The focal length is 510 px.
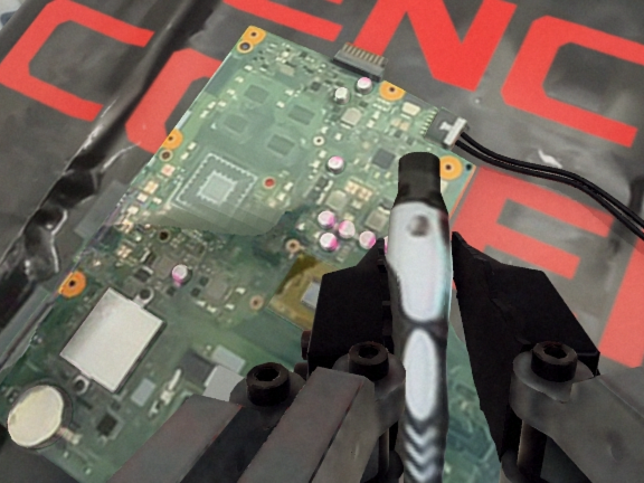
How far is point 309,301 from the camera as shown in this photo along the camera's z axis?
0.176 m

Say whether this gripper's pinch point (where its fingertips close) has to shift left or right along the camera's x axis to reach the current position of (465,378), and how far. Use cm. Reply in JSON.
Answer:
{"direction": "right", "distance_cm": 2.2}

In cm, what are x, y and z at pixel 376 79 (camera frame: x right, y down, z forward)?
(2.2, -6.6, 20.7)

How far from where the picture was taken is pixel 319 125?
202 mm

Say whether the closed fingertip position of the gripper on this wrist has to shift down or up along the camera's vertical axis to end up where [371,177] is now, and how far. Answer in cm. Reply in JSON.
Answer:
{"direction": "up", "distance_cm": 2.5}

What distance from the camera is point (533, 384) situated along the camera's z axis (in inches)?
2.44

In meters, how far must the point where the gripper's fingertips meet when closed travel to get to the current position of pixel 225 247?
0.083

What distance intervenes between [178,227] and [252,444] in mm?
148

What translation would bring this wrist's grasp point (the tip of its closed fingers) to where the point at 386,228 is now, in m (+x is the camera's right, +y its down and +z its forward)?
(-0.001, -0.005, 0.053)

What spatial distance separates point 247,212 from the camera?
19.2cm

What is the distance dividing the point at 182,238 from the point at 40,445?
0.080 meters

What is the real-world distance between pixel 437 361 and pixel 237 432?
7.0cm

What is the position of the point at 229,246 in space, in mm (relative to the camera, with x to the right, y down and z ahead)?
(-34, 2, 188)

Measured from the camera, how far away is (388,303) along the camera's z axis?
8.2 cm

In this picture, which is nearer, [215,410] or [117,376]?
[215,410]

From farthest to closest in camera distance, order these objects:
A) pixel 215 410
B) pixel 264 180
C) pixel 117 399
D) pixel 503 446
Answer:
1. pixel 264 180
2. pixel 117 399
3. pixel 503 446
4. pixel 215 410

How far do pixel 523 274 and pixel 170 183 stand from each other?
0.483ft

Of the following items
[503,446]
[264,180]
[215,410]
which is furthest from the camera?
[264,180]

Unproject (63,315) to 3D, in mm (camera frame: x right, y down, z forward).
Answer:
(-92, 26, 185)

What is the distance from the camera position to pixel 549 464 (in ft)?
0.217

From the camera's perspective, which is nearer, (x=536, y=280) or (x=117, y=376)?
(x=536, y=280)

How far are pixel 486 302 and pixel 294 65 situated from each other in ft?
0.520

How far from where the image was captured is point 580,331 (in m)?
0.074

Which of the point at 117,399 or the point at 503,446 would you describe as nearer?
the point at 503,446

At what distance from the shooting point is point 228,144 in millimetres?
203

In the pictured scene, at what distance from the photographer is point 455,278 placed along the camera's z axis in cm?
11.7

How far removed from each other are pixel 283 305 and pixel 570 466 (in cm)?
12.1
